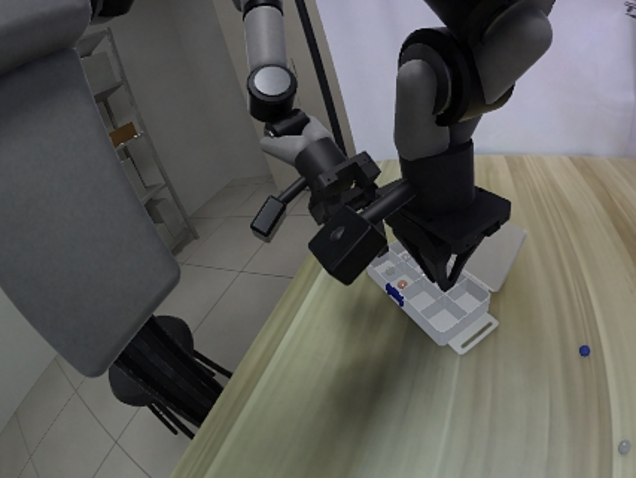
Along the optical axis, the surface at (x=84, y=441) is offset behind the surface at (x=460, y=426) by 73.4cm.
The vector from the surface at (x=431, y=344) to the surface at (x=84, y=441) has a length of 171.5cm.
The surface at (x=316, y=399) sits 22.8cm from the camera.
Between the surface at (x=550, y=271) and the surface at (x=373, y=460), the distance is 25.5cm.
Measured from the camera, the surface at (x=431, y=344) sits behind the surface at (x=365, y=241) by 5.8cm.
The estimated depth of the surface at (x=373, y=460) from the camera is 17.2cm.
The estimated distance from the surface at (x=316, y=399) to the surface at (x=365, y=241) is 14.8cm.
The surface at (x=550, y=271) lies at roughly 24.7cm from the camera.
